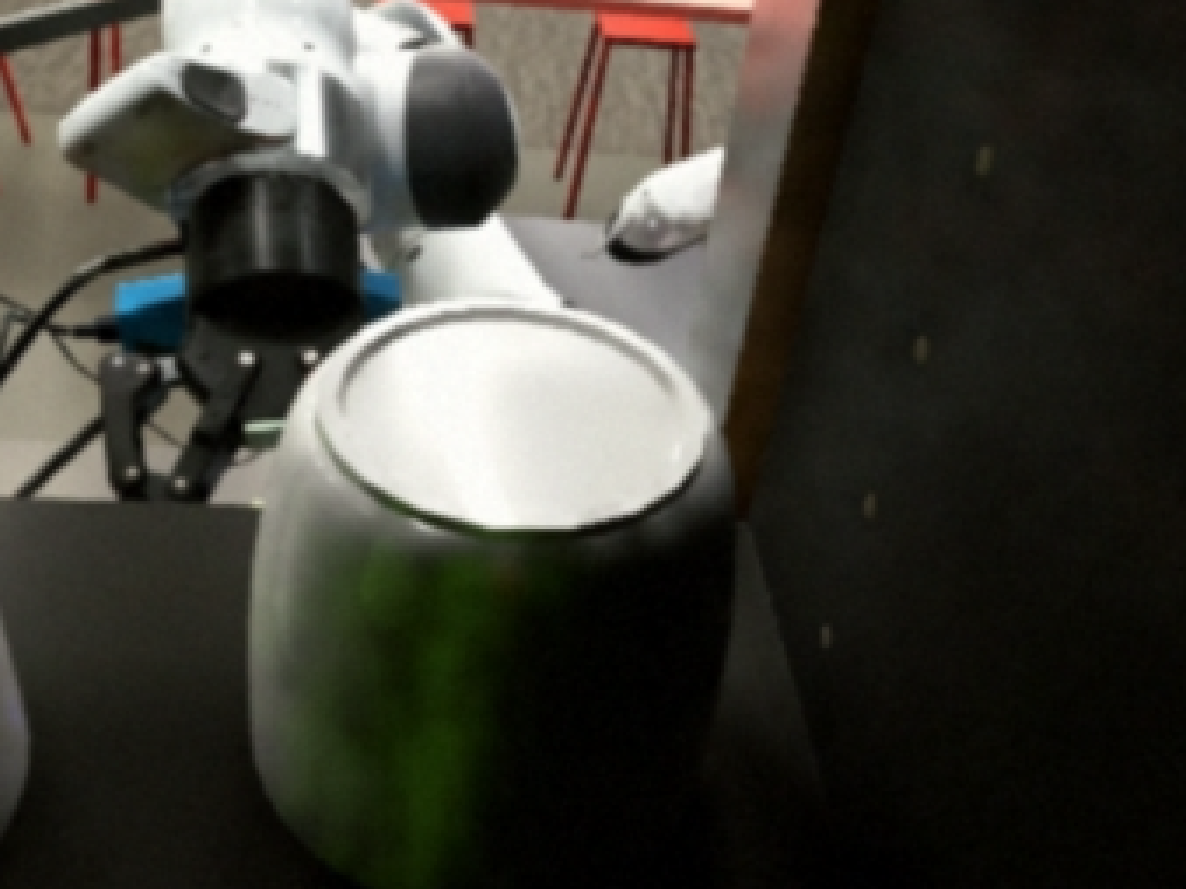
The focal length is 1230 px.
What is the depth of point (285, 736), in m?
0.194
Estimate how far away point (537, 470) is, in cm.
17.9
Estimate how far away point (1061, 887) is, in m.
0.147
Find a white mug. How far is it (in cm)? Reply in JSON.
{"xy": [428, 498], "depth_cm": 16.9}
